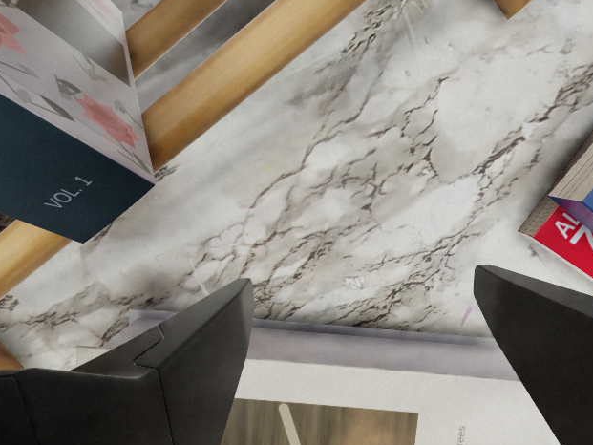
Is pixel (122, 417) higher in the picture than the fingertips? No
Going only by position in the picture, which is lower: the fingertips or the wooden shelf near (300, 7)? The fingertips
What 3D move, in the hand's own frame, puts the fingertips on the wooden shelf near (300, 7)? Left by 1.8 cm; up by 7.9 cm; forward by 0.6 cm
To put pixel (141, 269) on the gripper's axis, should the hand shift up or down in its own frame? Down
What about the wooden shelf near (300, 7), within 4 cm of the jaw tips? No
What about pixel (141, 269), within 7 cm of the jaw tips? No
